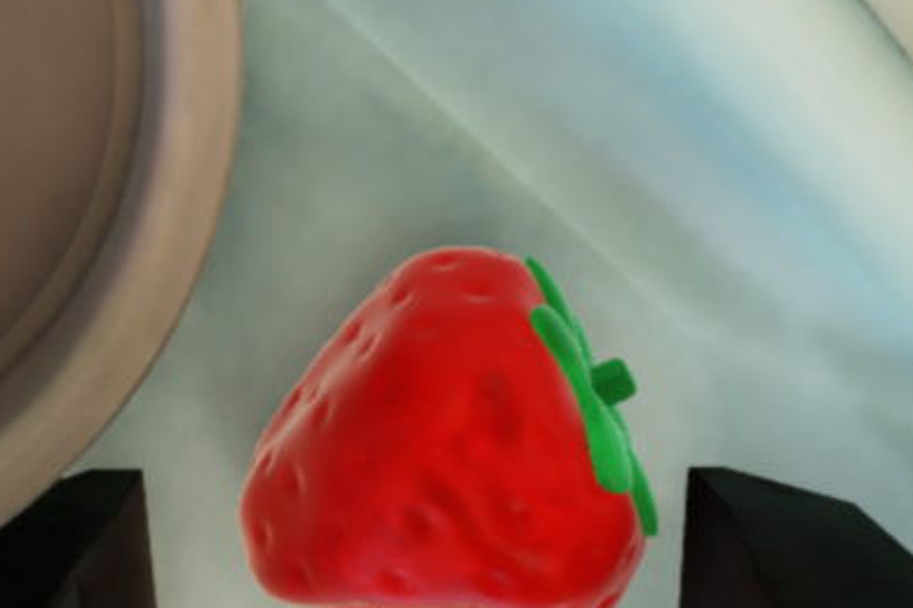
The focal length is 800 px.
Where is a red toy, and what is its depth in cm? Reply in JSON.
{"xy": [468, 386], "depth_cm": 6.8}
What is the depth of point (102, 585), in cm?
6.5
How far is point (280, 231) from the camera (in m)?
0.10
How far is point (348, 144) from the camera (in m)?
0.10
